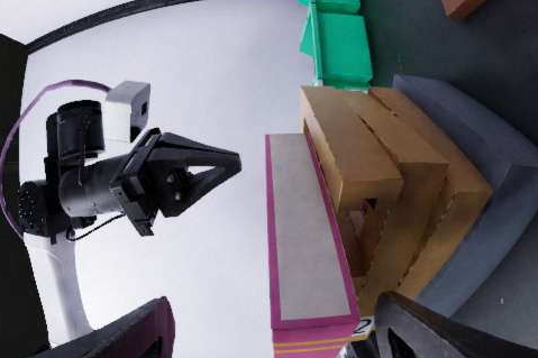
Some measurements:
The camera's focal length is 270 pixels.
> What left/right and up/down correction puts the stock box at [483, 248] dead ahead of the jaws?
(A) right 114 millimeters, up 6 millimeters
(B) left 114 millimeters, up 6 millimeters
(A) right 114 millimeters, up 6 millimeters
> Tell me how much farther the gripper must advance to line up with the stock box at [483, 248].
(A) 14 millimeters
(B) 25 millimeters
(B) 25 millimeters
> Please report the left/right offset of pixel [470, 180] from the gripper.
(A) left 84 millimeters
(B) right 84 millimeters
(B) right 84 millimeters
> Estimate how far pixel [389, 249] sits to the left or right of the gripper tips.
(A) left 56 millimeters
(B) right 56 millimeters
(B) right 56 millimeters
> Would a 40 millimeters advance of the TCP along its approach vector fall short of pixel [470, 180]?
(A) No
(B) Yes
(A) No
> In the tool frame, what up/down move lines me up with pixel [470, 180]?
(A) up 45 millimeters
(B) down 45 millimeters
(A) up 45 millimeters
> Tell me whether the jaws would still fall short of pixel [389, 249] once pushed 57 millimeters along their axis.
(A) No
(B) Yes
(A) No
